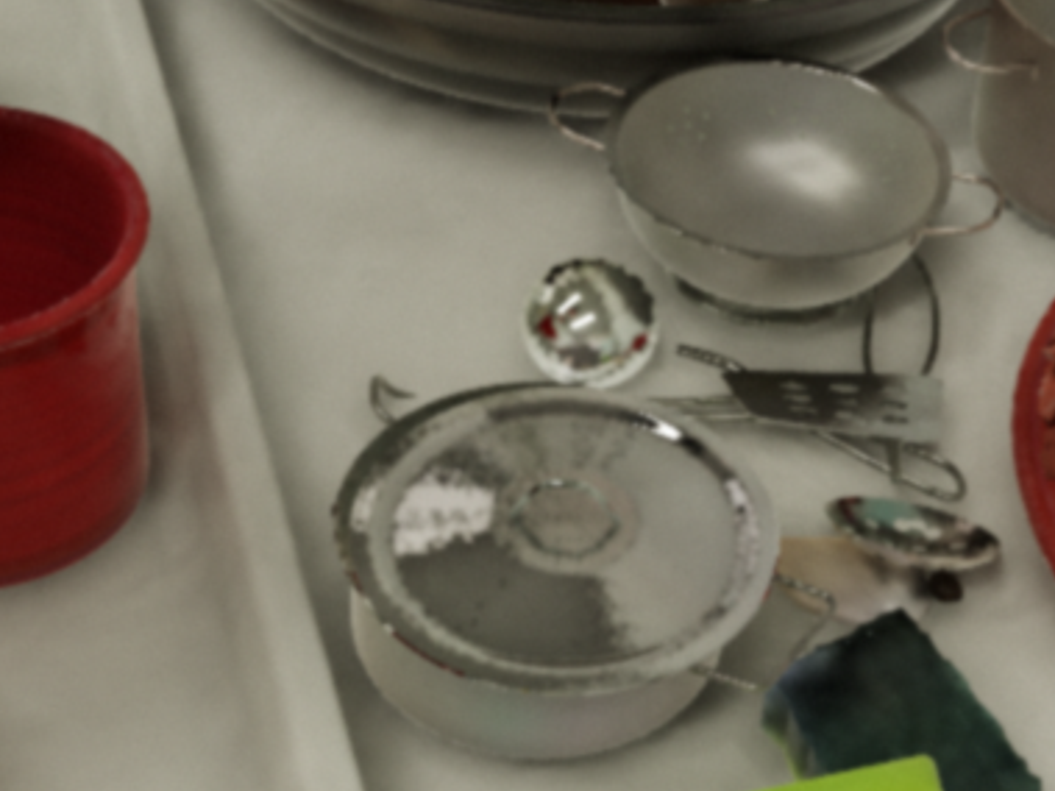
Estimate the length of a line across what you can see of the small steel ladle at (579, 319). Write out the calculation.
Actual size ≈ 3.6 cm
Edges: (523, 308), (656, 335)
Size in pixels = √((656 − 523)² + (335 − 308)²) = 136 px
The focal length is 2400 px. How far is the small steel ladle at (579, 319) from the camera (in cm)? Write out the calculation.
Depth = focal length × actual size ÷ size in pixels = 2400 × 3.6 ÷ 136 = 63.5 cm
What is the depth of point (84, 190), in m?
0.57
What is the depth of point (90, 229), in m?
0.58
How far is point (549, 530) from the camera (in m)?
0.55
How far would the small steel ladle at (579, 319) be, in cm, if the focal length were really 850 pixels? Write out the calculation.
Depth = focal length × actual size ÷ size in pixels = 850 × 3.6 ÷ 136 = 22.5 cm
